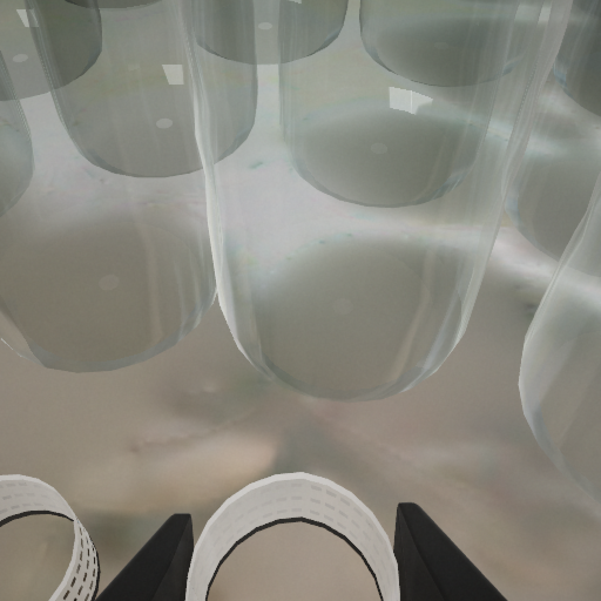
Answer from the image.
The estimated depth of the white ring @ (x=252, y=515) from the camera is 11.5 centimeters.
The direct distance between the white ring @ (x=252, y=515) and point (x=437, y=565) works out to 3.9 centimeters.
From where the picture was taken, point (x=85, y=576) is about 13.9 centimeters away.
